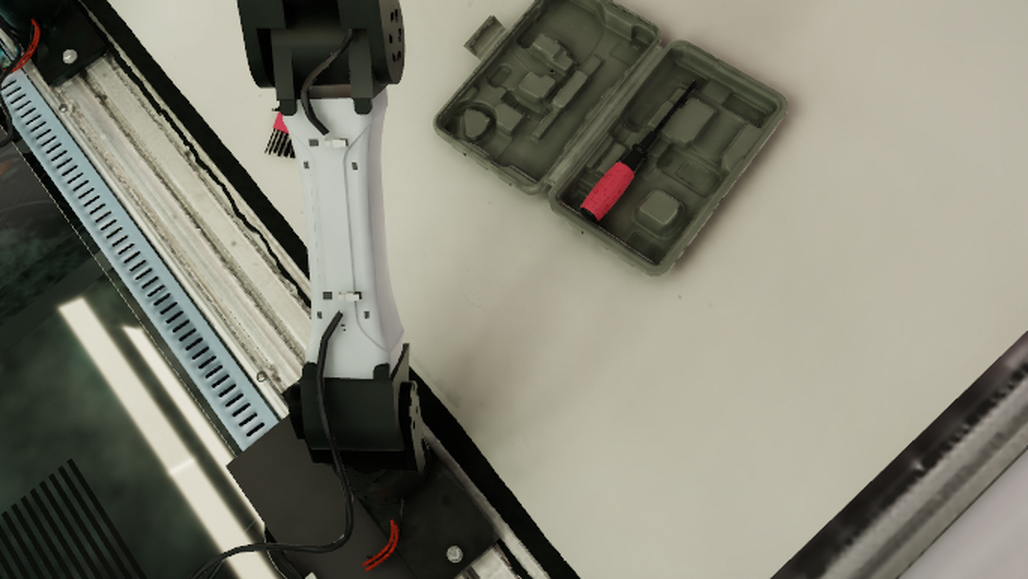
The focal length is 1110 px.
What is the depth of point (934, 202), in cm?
92.5
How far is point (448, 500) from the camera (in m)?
0.86
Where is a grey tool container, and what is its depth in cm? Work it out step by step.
Location: (508, 119)
Edge pixels: (478, 28), (726, 193)
Span in the image = √((726 − 478)² + (193 − 28)²) = 298 px
True span ≈ 27.0 cm
Distance = focal length × true span ÷ span in the image = 1110 × 27.0 ÷ 298 = 100.6 cm
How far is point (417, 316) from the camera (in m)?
0.94
